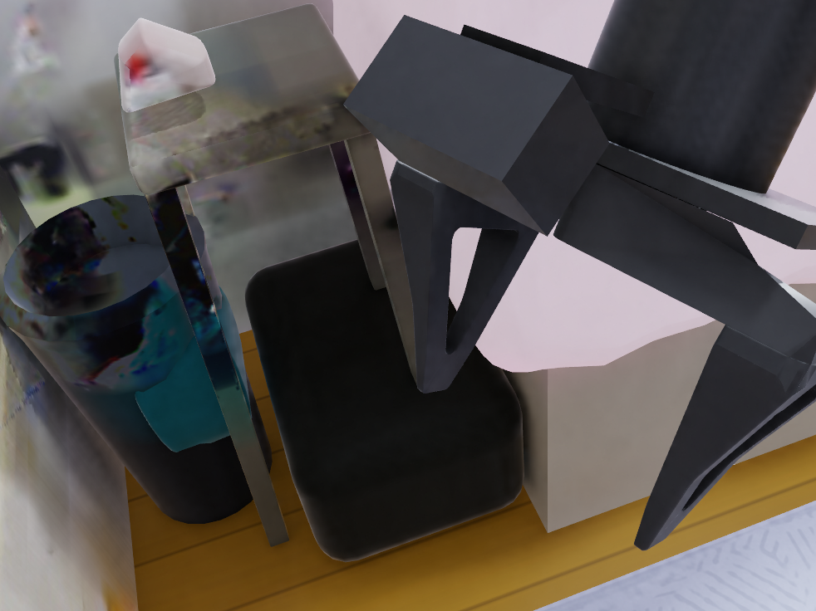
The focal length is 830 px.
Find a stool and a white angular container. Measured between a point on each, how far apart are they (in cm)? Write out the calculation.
Stool: pixel (266, 85), depth: about 84.5 cm
White angular container: pixel (154, 75), depth: about 76.3 cm
Difference across the image: about 9.0 cm
Depth difference = 84.5 - 76.3 = 8.2 cm
Distance = sqrt(difference across the image^2 + depth difference^2) = sqrt(9.0^2 + 8.2^2) = 12.2 cm
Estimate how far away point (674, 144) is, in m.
0.203
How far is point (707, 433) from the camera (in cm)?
20.1
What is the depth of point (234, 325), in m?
1.159
